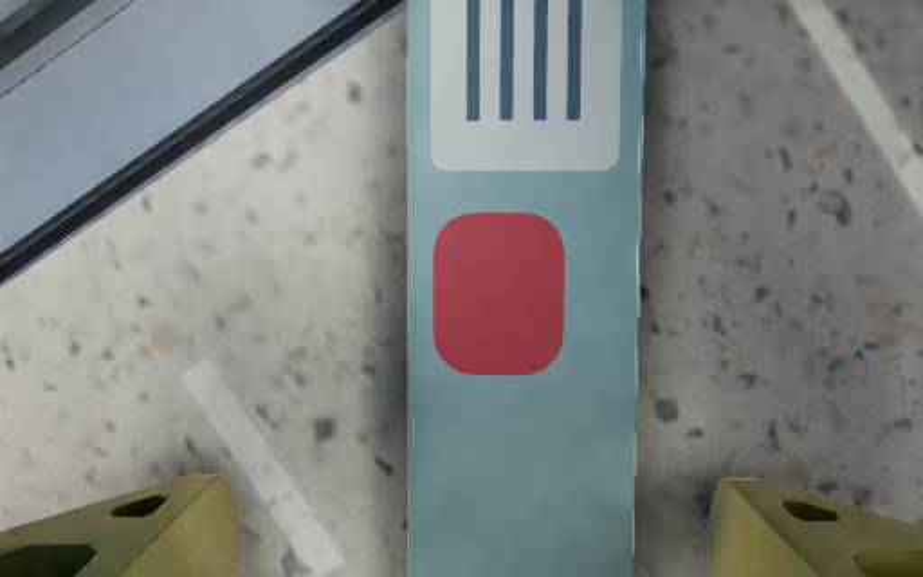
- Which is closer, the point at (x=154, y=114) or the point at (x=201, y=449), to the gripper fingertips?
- The point at (x=201, y=449)
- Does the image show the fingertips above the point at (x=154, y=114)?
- No
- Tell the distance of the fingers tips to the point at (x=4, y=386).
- 7.2 cm
